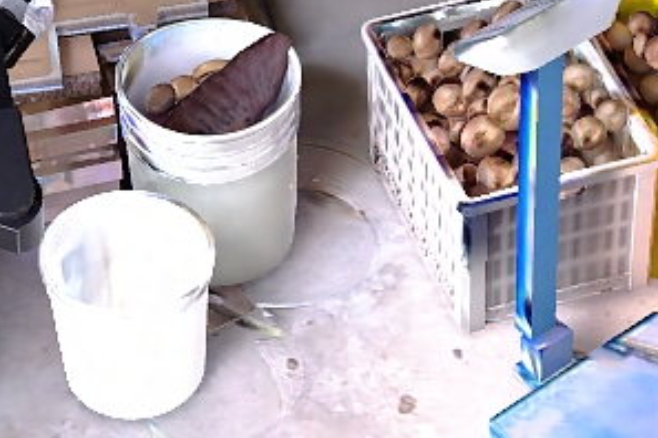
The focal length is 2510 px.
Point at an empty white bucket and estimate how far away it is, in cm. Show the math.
Pixel: (96, 277)
Edges: (126, 190), (126, 418)
Size in the image = 418 - 190 = 228 px
Real size ≈ 35.3 cm
Distance = focal length * real size / size in the image = 2510 * 35.3 / 228 = 388.6 cm
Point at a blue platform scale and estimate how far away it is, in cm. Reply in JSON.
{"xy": [614, 401], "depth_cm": 374.8}
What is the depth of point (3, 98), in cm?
352.5
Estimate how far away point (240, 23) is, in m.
4.162
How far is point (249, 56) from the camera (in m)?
4.088
